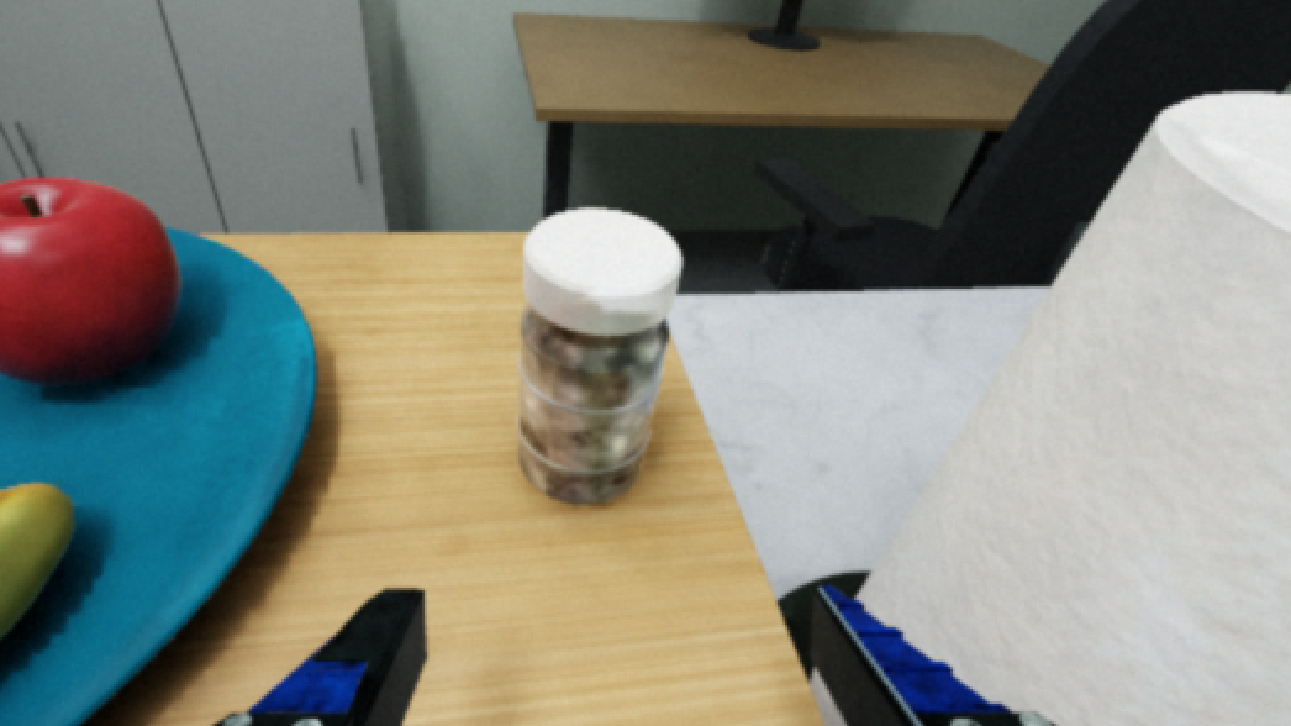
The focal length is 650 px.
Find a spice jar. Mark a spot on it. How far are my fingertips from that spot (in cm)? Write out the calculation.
Where the fingertips would meet: pixel (617, 603), depth ≈ 11.9 cm
Spice jar: pixel (576, 460), depth ≈ 19.6 cm
Ahead = object depth − fingertip depth = 19.6 − 11.9 = 7.7 cm
Right of the fingertips ≈ -0.8 cm
Down from the fingertips ≈ -0.9 cm
Straight-line distance = √(ahead² + right² + down²) = √(7.7² + (-0.8)² + (-0.9)²) = 7.8 cm
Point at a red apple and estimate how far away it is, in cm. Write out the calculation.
Pixel: (85, 285)
Edge pixels: (48, 178), (48, 385)
Size in pixels = 385 − 178 = 207 px
True size ≈ 7.0 cm
Depth = focal length × true size / size in pixels = 650 × 7.0 / 207 = 22.0 cm
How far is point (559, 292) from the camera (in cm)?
16.3
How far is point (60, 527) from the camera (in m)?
0.168
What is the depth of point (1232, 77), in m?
0.875
